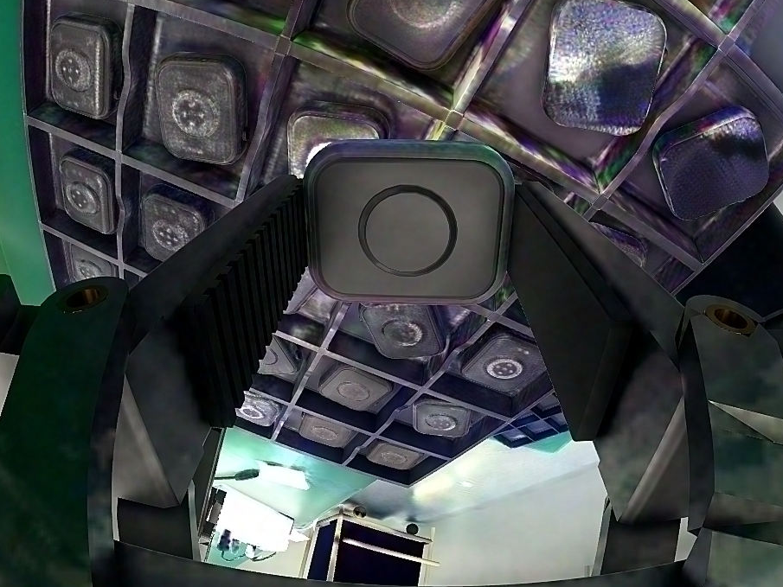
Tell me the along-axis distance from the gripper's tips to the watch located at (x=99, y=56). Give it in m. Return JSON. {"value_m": 0.062}
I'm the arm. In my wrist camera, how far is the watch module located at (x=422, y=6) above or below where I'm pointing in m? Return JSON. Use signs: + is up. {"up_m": 0.057}
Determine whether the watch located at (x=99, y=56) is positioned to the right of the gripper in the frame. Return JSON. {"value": false}
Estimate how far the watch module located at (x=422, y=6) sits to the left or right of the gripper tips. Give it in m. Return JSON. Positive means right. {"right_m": 0.004}
